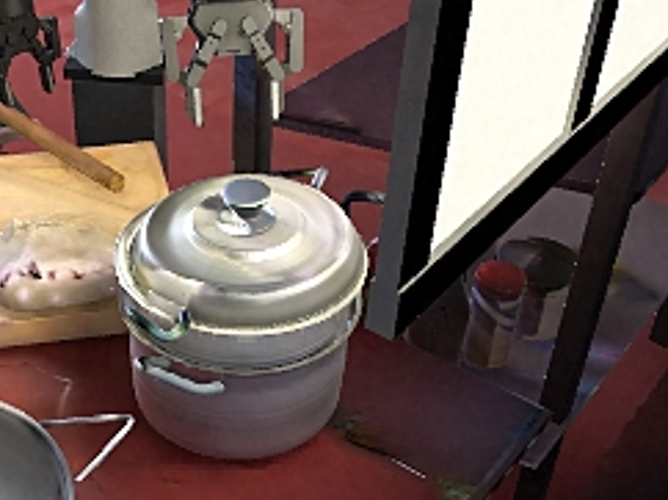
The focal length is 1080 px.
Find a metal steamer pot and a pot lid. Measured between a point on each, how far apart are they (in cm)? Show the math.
Metal steamer pot: pixel (288, 343), depth: about 105.6 cm
Pot lid: pixel (263, 272), depth: about 104.8 cm
Gap in the image plane: about 7.4 cm
Depth gap = 105.6 - 104.8 = 0.8 cm
Distance = sqrt(gap in the image plane^2 + depth gap^2) = sqrt(7.4^2 + 0.8^2) = 7.4 cm
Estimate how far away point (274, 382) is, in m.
1.082
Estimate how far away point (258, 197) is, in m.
1.065
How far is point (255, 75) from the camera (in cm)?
127.5
